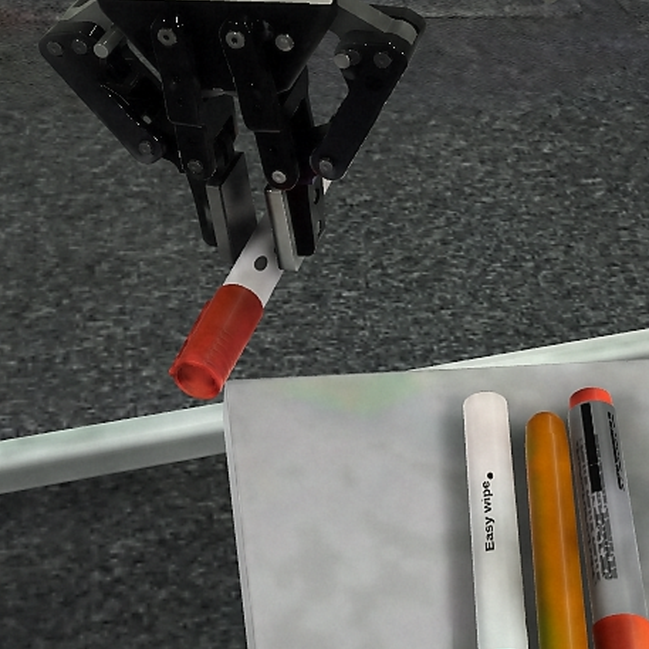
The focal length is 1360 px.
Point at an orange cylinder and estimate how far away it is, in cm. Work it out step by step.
Position in the image: (558, 547)
Endpoints: (531, 540), (577, 537)
Size in pixels = √((577 − 531)² + (540 − 537)²) = 46 px
Actual size ≈ 1.6 cm
Distance = focal length × actual size / size in pixels = 1360 × 1.6 / 46 = 47.3 cm
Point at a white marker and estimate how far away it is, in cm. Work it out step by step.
Position in the image: (492, 615)
Endpoints: (470, 526), (516, 522)
Size in pixels = √((516 − 470)² + (526 − 522)²) = 46 px
Actual size ≈ 1.6 cm
Distance = focal length × actual size / size in pixels = 1360 × 1.6 / 46 = 47.3 cm
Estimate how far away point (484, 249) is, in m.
1.615
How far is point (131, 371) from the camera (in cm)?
145.7
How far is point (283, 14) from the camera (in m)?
0.427
